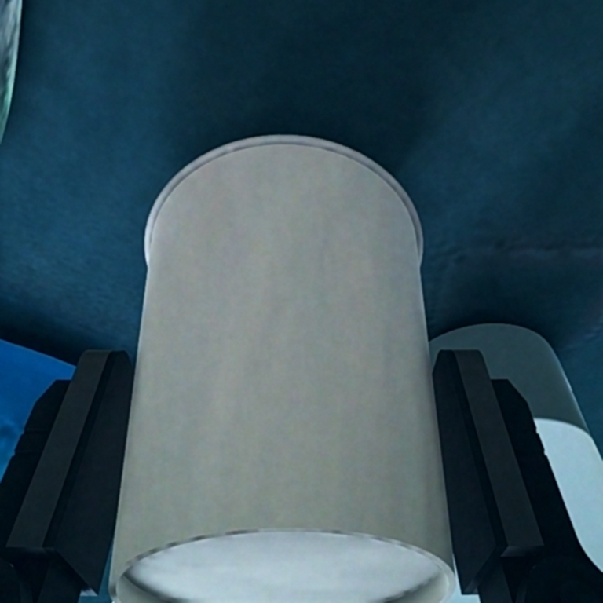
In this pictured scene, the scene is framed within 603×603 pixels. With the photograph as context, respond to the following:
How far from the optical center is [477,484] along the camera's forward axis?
7.8 cm

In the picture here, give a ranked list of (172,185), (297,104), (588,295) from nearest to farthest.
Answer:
(172,185)
(297,104)
(588,295)

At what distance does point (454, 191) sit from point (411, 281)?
0.074 m

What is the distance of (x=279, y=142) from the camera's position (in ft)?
0.368

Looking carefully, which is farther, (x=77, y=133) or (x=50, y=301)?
(x=50, y=301)

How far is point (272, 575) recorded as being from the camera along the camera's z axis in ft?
0.278

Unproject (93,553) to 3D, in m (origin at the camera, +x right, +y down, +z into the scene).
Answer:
(-0.034, 0.041, 0.085)

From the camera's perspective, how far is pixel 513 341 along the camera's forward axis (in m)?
0.198

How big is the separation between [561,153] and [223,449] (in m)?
0.142

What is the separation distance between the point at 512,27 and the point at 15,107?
136 millimetres

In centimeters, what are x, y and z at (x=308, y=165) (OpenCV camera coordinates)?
(0.2, -2.9, 10.9)

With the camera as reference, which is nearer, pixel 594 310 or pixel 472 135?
pixel 472 135

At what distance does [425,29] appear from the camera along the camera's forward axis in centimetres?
13.3

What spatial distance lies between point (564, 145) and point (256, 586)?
14.6 cm

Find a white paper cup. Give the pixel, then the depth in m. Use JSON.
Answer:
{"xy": [246, 392], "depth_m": 0.074}

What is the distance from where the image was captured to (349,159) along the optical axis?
11.5 centimetres

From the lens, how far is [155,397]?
0.082 metres

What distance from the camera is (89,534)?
0.083 metres
